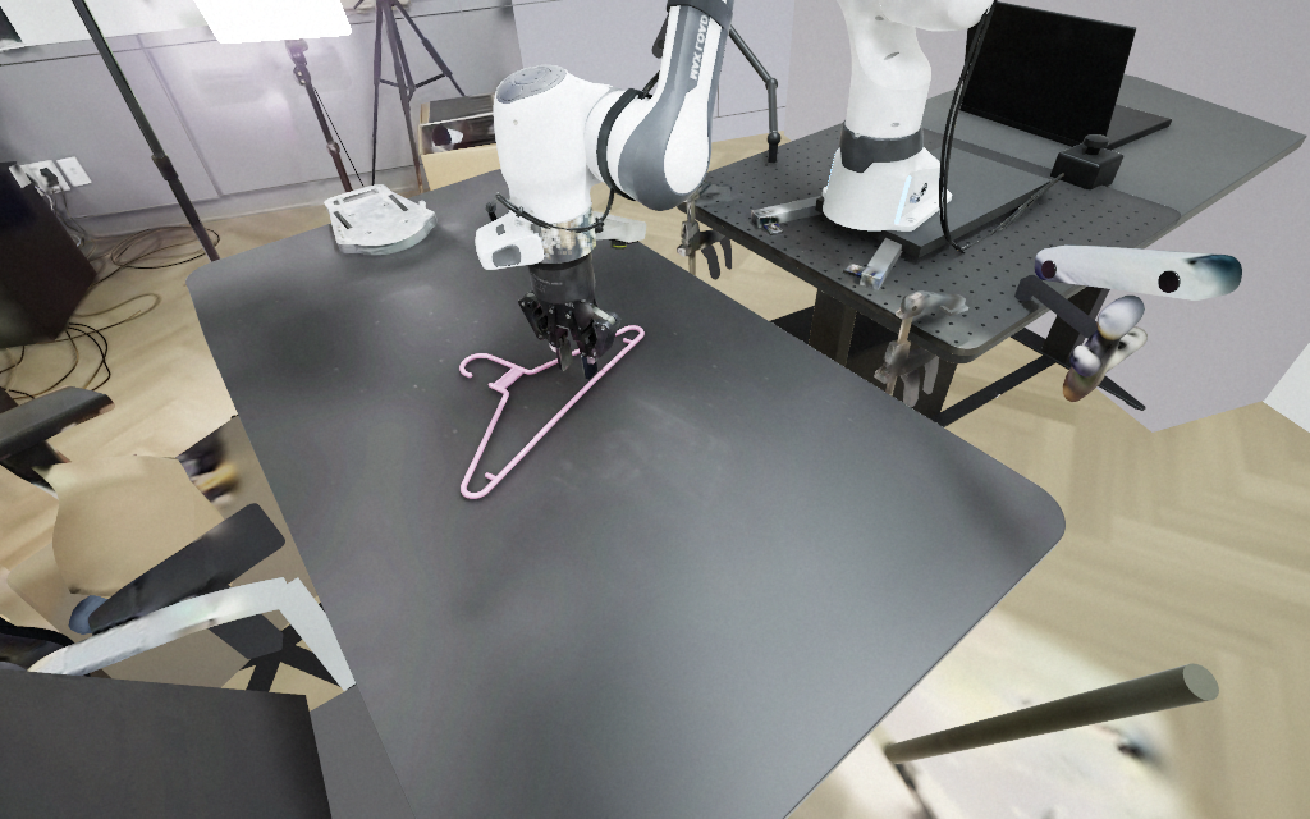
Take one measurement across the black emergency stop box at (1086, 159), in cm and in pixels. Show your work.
True span: about 10.1 cm
Edges: (1063, 151), (1117, 171)
Apparent span = sqrt((1117 - 1063)^2 + (171 - 151)^2) = 58 px
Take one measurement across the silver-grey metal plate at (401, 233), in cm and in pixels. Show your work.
True span: about 17.5 cm
Edges: (335, 234), (424, 205)
Apparent span = sqrt((424 - 335)^2 + (234 - 205)^2) = 94 px
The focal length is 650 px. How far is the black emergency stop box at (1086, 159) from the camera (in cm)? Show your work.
Depth = focal length * true span / apparent span = 650 * 10.1 / 58 = 113.2 cm
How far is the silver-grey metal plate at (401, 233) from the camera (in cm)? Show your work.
Depth = focal length * true span / apparent span = 650 * 17.5 / 94 = 121.0 cm
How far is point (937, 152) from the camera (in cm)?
124.3
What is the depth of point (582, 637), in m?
0.64
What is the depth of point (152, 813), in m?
0.66
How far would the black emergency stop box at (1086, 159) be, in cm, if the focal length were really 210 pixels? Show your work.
Depth = focal length * true span / apparent span = 210 * 10.1 / 58 = 36.6 cm
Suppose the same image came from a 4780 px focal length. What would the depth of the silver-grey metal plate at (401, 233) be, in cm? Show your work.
Depth = focal length * true span / apparent span = 4780 * 17.5 / 94 = 889.9 cm
